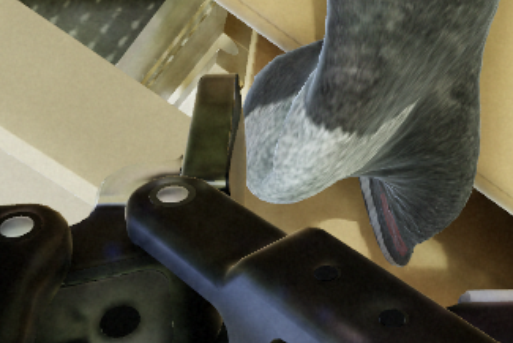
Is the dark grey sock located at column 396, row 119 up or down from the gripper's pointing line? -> Move down.
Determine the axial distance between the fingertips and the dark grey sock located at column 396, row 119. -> Roughly 5.3 cm ahead of the tips.
